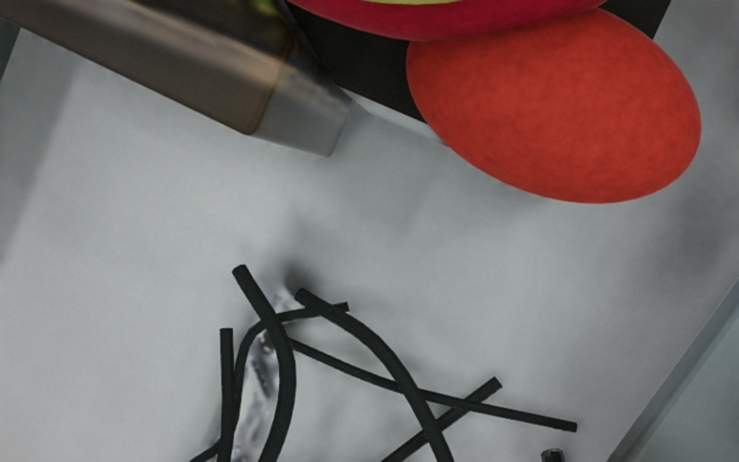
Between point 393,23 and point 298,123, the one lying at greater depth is point 298,123.
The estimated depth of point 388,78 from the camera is 214 millimetres.
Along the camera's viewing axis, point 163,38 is 191 millimetres out.
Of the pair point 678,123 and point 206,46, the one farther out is point 206,46.
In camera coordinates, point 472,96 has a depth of 157 millimetres.
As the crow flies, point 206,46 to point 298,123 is 44 millimetres.
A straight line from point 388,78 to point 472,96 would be 62 millimetres long.
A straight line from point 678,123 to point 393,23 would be 70 millimetres long.
